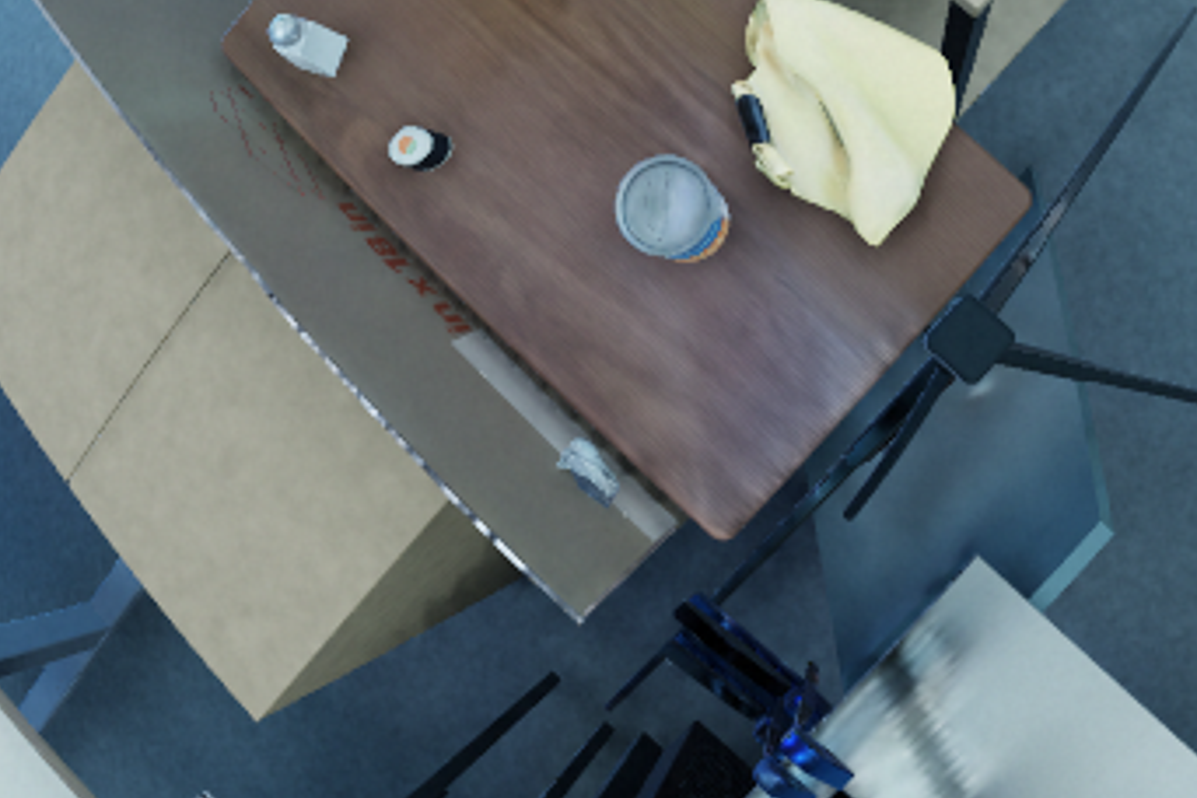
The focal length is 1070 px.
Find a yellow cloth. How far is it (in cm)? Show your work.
Pixel: (841, 89)
Edges: (751, 77), (933, 159)
Size in pixels = sqrt((933 - 751)^2 + (159 - 77)^2) = 200 px
True size: about 14.4 cm
Depth = focal length * true size / size in pixels = 1070 * 14.4 / 200 = 77.0 cm
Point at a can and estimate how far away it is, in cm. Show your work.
Pixel: (673, 197)
Edges: (616, 208), (728, 208)
Size in pixels = 728 - 616 = 112 px
True size: about 7.5 cm
Depth = focal length * true size / size in pixels = 1070 * 7.5 / 112 = 71.7 cm
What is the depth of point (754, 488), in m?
0.749
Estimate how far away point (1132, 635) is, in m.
1.364
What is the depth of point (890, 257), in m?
0.751
